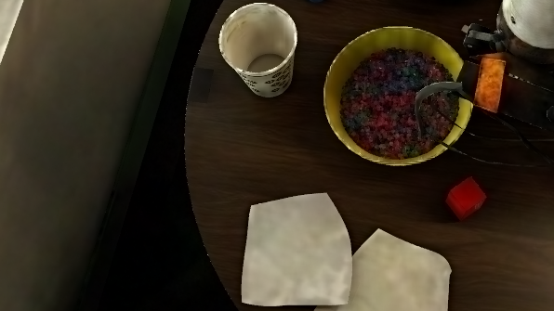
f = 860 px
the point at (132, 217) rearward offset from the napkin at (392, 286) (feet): 3.8
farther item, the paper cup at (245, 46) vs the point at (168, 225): point at (168, 225)
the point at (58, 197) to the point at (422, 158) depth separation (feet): 2.4
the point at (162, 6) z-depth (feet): 7.0
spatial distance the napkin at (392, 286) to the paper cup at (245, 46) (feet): 1.1
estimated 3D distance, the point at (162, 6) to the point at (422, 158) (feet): 4.2
